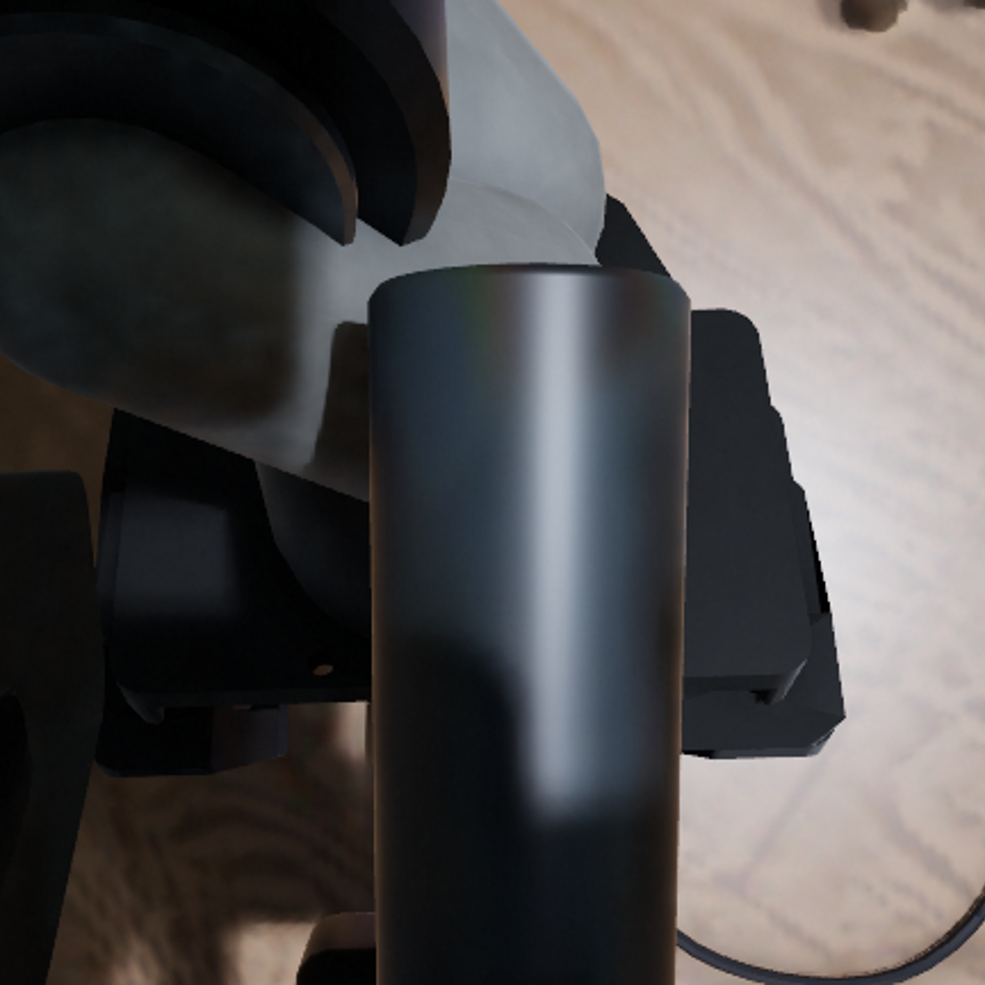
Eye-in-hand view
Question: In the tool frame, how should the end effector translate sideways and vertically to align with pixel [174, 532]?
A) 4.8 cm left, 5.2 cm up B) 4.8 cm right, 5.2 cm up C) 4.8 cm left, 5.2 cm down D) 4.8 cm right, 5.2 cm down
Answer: C) 4.8 cm left, 5.2 cm down

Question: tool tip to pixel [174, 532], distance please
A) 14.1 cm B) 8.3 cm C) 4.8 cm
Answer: A) 14.1 cm

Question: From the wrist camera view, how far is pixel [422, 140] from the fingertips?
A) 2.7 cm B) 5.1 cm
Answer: B) 5.1 cm

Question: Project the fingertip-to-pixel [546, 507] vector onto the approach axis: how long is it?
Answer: 1.6 cm.

